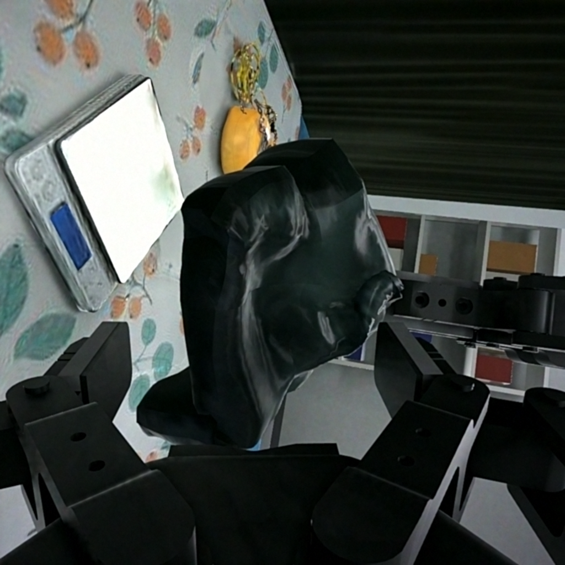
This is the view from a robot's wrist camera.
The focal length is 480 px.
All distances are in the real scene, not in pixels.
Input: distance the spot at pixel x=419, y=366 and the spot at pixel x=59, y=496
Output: ~8.4 cm
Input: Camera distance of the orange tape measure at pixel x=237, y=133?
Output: ~44.2 cm
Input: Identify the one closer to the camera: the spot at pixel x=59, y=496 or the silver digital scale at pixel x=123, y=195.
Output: The spot at pixel x=59, y=496
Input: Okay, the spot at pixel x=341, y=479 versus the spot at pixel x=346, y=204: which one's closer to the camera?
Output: The spot at pixel x=341, y=479
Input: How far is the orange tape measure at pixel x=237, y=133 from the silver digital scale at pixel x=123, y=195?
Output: ~17.9 cm
